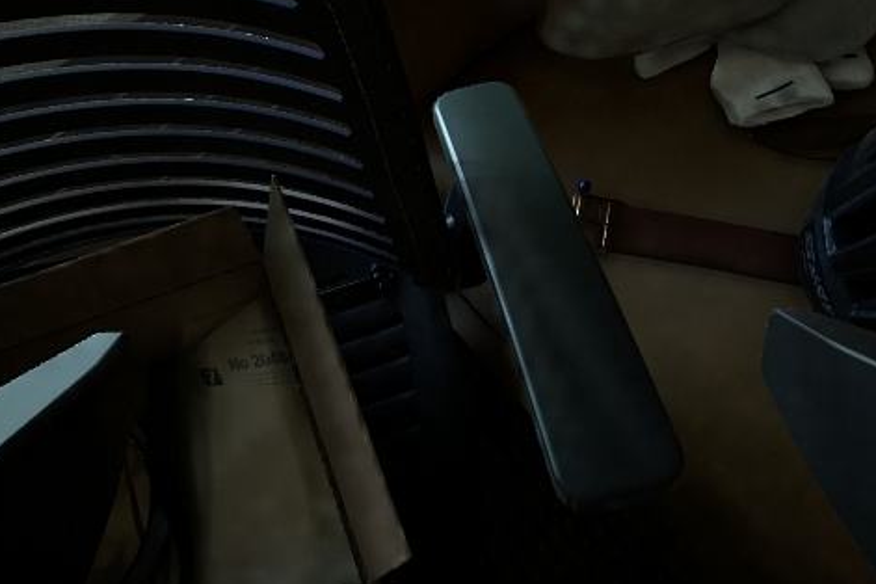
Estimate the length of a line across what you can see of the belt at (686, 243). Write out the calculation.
Real size ≈ 4.1 cm
Endpoints: (682, 264), (692, 216)
Size in the image = sqrt((692 - 682)^2 + (264 - 216)^2) = 49 px
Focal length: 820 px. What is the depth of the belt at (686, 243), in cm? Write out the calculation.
Depth = focal length * real size / size in the image = 820 * 4.1 / 49 = 68.6 cm
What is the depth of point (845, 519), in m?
0.097
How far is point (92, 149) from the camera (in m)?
0.468
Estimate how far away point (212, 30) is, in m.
0.385
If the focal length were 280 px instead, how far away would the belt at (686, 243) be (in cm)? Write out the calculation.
Depth = focal length * real size / size in the image = 280 * 4.1 / 49 = 23.4 cm
